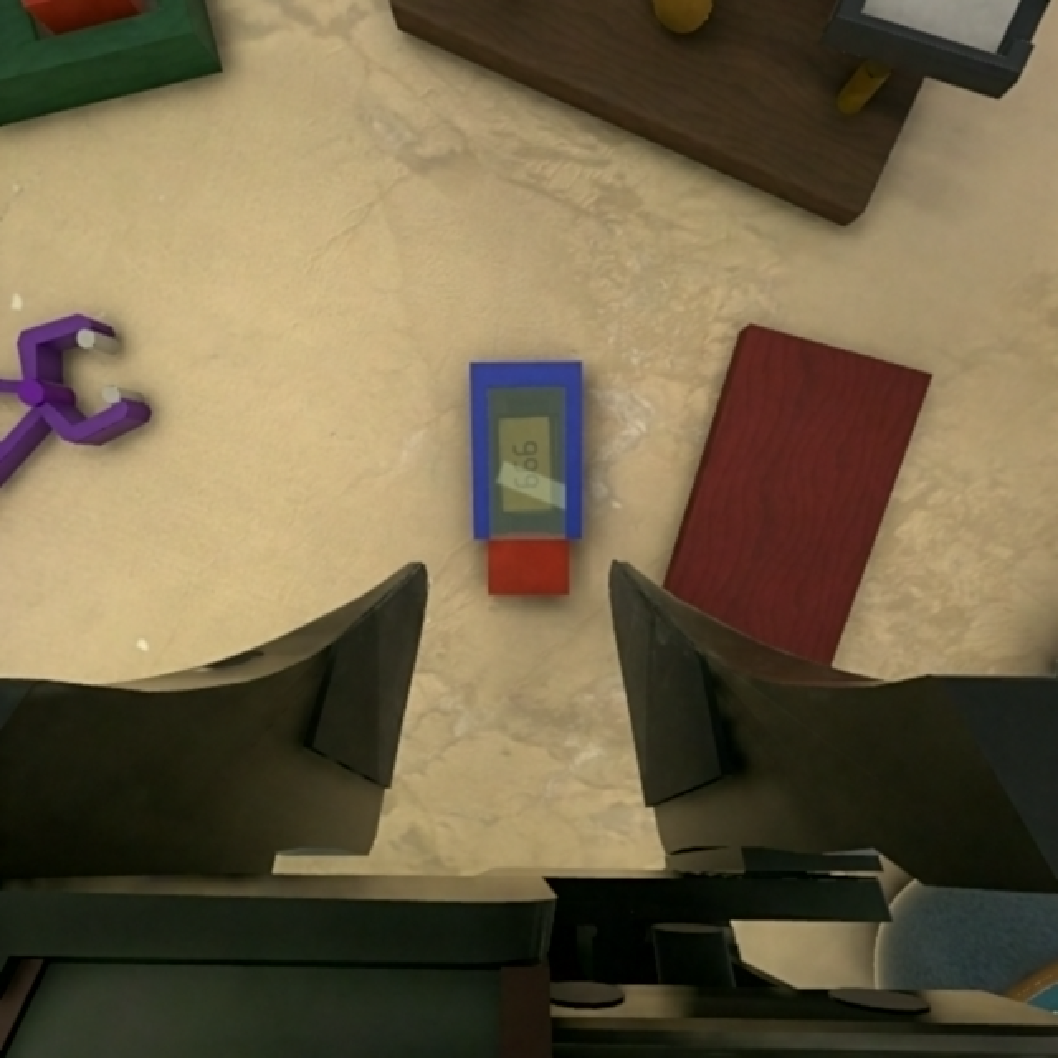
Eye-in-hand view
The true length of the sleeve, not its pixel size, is 7.2cm.
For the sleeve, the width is 4.6cm.
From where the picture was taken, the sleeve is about 18.1cm away.
